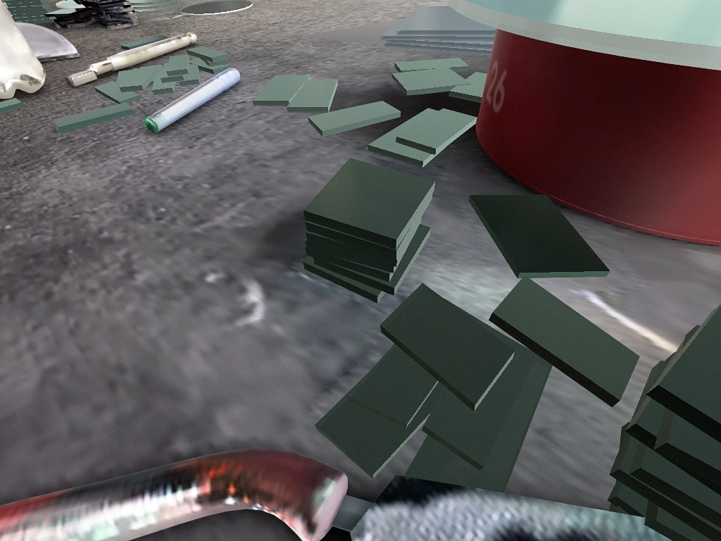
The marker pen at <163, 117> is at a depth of 30.2cm.
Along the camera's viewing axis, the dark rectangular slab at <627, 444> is 9.5cm out.
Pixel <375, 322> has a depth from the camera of 15.8cm.
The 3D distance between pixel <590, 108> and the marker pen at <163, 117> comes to 32.0cm.
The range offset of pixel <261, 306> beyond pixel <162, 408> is 3.3cm.
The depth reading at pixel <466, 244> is 19.2cm.
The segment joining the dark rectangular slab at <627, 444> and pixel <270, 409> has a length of 11.4cm.
